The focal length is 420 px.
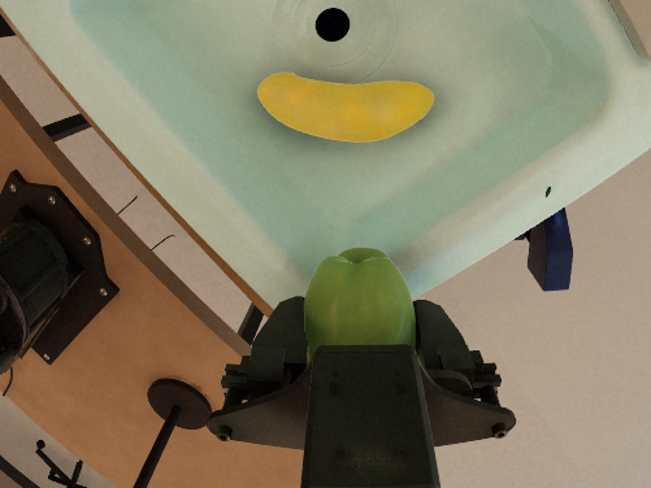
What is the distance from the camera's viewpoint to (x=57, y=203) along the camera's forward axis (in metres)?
0.318

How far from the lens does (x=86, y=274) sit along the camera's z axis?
0.349 metres

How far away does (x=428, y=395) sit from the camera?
11.4 centimetres

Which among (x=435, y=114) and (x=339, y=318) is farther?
(x=435, y=114)

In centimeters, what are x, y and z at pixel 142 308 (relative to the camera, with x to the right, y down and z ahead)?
(-17.2, 5.8, 36.5)

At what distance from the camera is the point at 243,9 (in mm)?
192

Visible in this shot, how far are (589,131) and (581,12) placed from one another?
50 mm

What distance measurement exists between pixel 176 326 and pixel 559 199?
0.332 m

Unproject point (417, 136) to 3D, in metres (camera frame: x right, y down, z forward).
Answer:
(0.048, -0.057, 0.211)

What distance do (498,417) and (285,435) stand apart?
0.070 meters

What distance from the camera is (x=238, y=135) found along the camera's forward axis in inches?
8.25

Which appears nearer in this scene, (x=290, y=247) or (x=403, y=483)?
(x=403, y=483)

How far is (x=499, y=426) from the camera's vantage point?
0.118m

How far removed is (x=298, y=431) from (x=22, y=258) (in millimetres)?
297

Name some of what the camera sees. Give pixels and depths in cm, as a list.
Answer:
- yellow toy banana [359, 104]: 18.0 cm

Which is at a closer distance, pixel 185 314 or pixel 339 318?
pixel 339 318

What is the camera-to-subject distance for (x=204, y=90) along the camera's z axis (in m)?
0.206

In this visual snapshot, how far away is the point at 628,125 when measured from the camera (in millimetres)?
139
